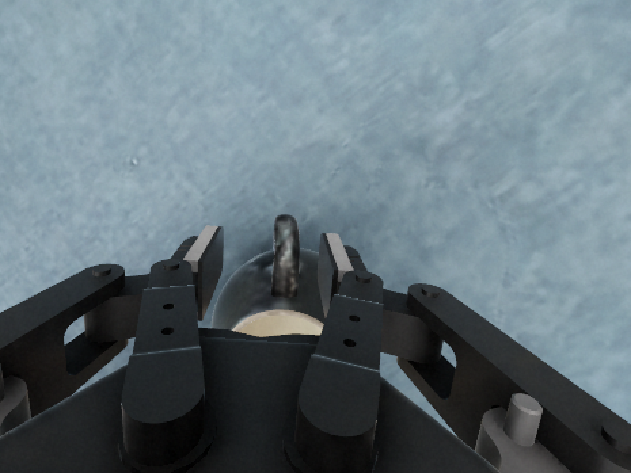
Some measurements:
Prompt: How deep is the spot at 277,190 relative to the fingertips, in the gripper's pointing direction?
Response: approx. 7.9 centimetres

Prompt: How much do the fingers need to go left or right to get in line with the spot at 277,190?
Response: 0.1 centimetres right

